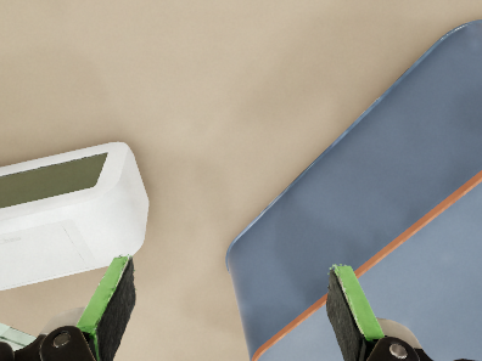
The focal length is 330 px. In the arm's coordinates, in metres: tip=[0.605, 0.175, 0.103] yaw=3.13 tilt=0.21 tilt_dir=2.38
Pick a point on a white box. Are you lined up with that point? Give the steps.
White box: at (52, 213)
Where the gripper would land: (214, 160)
Error right in the picture ≈ -0.088 m
Error up in the picture ≈ 0.013 m (measured parallel to the ground, though from here the point appears below the landing spot)
Picture right, in the arm's axes = (cos(yaw), sin(yaw)) = (cos(3.13), sin(3.13)) = (-1.000, 0.012)
Picture up, in the arm's axes = (-sin(yaw), cos(yaw)) = (-0.012, -1.000)
Move = error right * picture right + error up * picture up = -0.088 * (-1.000, 0.012) + 0.013 * (-0.012, -1.000) = (0.088, -0.014) m
Target = tip + move = (0.605, 0.175) + (0.088, -0.014) = (0.693, 0.161) m
Length of the move = sqrt(0.088^2 + (-0.014)^2) = 0.089 m
Lined up (within 0.02 m)? 0.089 >= 0.02, so no
